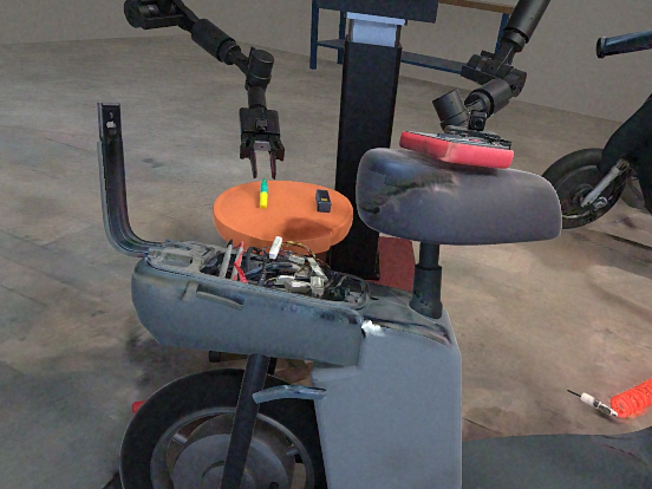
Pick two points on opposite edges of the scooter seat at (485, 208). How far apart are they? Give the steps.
True size ≈ 28.0 cm
Opposite edges: (355, 185), (562, 222)
Size in the image = √((562 - 355)² + (222 - 185)²) = 210 px
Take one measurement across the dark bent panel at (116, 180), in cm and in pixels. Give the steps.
True size ≈ 18.9 cm
Opposite edges: (98, 118), (139, 257)
Size in the image = √((139 - 98)² + (257 - 118)²) = 145 px
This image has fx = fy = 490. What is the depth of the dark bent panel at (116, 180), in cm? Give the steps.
Distance from the camera = focal length · true size / size in the image = 490 · 18.9 / 145 = 63.9 cm
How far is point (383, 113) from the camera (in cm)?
141.4
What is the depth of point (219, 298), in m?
0.653
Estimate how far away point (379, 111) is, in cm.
141.0
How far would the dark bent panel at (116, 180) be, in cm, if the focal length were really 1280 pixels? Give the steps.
Distance from the camera = focal length · true size / size in the image = 1280 · 18.9 / 145 = 166.8 cm
